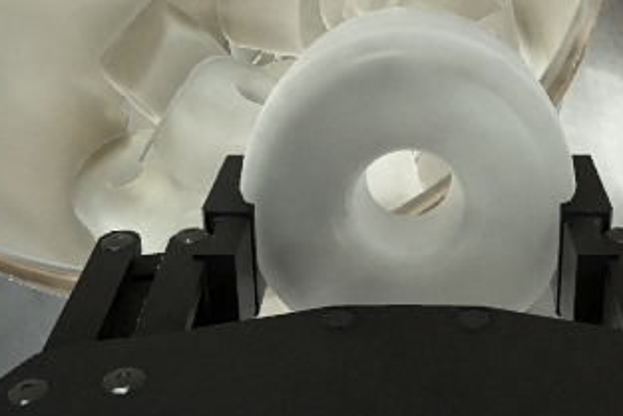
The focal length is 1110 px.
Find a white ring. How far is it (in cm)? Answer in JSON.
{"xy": [307, 257], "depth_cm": 16.6}
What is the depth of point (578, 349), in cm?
12.5
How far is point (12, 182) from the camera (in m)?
0.41
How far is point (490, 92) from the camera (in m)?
0.16
